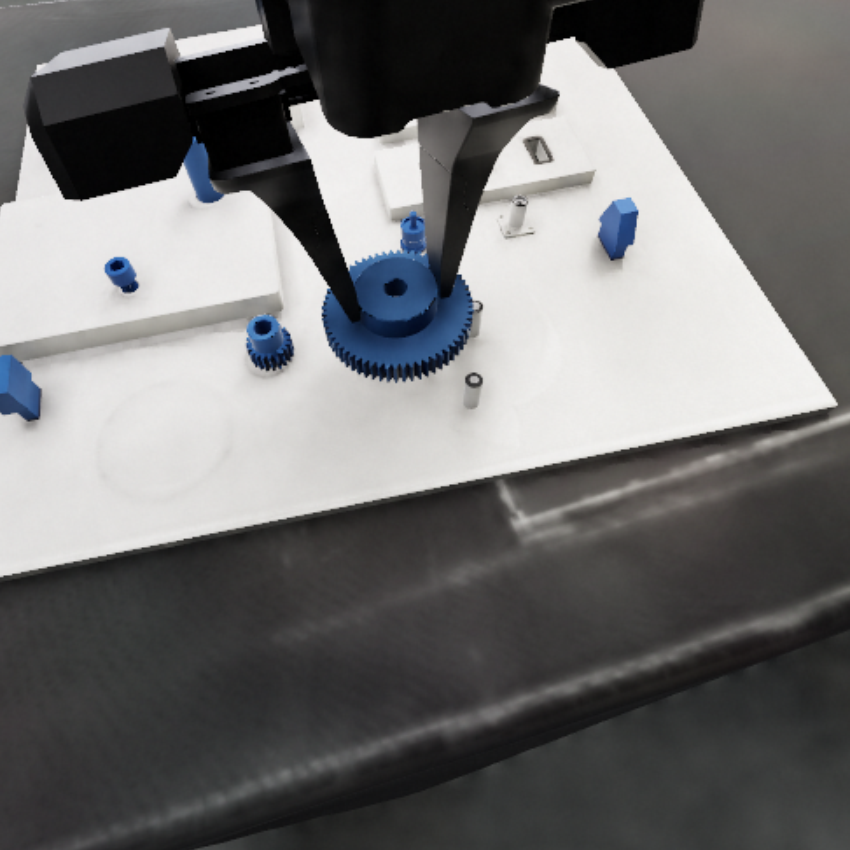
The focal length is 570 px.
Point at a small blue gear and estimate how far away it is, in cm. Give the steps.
Position in the image: (266, 338)
Opposite edges: (259, 314), (276, 367)
Apparent size = √((276 − 259)² + (367 − 314)²) = 56 px
Real size ≈ 2.6 cm
Distance from the camera = focal length × real size ÷ apparent size = 570 × 2.6 ÷ 56 = 26.5 cm
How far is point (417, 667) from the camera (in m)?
0.216
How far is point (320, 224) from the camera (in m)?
0.188
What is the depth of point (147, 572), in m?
0.241
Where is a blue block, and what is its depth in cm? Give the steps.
Position in the image: (25, 397)
Opposite edges: (9, 414), (14, 358)
Apparent size = √((14 − 9)² + (414 − 358)²) = 56 px
Real size ≈ 2.5 cm
Distance from the camera = focal length × real size ÷ apparent size = 570 × 2.5 ÷ 56 = 25.4 cm
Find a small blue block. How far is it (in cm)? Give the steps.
Position in the image: (623, 212)
Opposite edges: (618, 199), (618, 258)
Apparent size = 258 − 199 = 59 px
Real size ≈ 2.9 cm
Distance from the camera = focal length × real size ÷ apparent size = 570 × 2.9 ÷ 59 = 28.0 cm
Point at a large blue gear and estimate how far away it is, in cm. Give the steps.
Position in the image: (418, 317)
Opposite edges: (321, 316), (471, 316)
Apparent size = 471 − 321 = 150 px
Real size ≈ 6.1 cm
Distance from the camera = focal length × real size ÷ apparent size = 570 × 6.1 ÷ 150 = 23.2 cm
